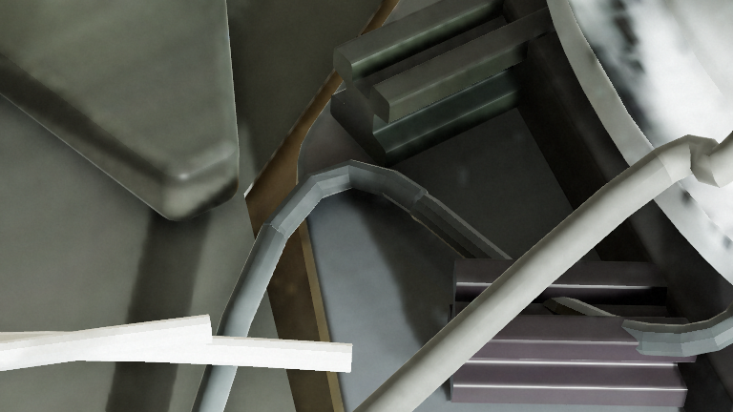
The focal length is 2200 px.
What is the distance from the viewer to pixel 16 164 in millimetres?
469

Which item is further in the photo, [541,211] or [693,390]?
[541,211]

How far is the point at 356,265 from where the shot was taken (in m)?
0.442

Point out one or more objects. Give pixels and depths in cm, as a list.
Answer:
- grey cord [261,263]: 43.6 cm

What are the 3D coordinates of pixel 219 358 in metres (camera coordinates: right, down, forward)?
(-0.026, 0.027, 0.397)

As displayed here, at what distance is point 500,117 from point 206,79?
0.063 metres

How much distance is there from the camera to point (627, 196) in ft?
1.160

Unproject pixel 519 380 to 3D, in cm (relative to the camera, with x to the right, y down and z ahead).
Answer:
(2.9, 3.3, 41.6)

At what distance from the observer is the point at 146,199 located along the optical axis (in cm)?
45.9

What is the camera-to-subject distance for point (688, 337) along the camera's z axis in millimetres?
403

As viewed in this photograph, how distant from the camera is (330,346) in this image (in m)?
0.397

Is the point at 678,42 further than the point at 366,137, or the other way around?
the point at 366,137

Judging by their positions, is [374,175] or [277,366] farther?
[374,175]

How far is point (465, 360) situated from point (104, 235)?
131 millimetres

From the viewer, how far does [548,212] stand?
454 mm

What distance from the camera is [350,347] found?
0.397 meters

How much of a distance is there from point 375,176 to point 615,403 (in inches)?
2.70

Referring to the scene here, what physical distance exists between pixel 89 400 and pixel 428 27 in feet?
0.344
